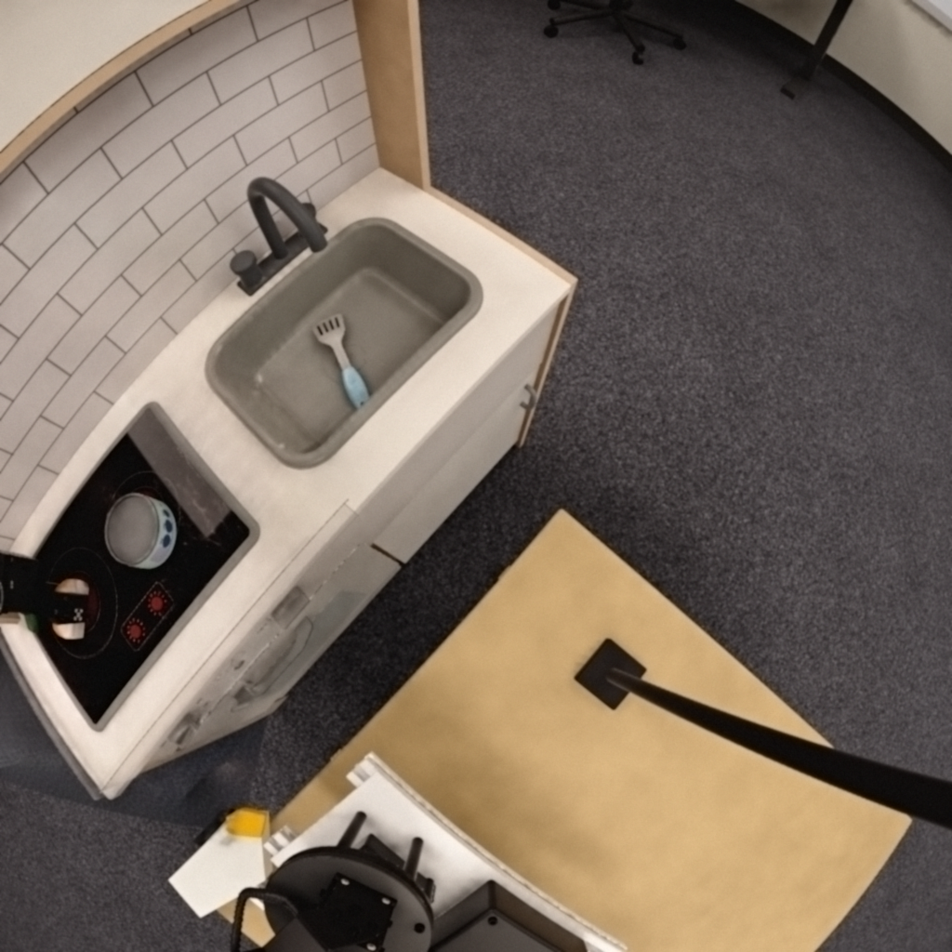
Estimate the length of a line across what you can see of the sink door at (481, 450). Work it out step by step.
Real size ~ 30.4 cm
Opposite edges: (388, 553), (535, 393)
Apparent size = sqrt((535 - 388)**2 + (553 - 393)**2) = 217 px
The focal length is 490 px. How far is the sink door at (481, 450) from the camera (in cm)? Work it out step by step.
Distance = focal length * real size / apparent size = 490 * 30.4 / 217 = 68.6 cm
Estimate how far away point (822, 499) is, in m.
0.95
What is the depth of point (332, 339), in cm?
48.2
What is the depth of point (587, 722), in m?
0.36
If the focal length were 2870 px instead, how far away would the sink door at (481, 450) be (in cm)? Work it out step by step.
Distance = focal length * real size / apparent size = 2870 * 30.4 / 217 = 402.1 cm
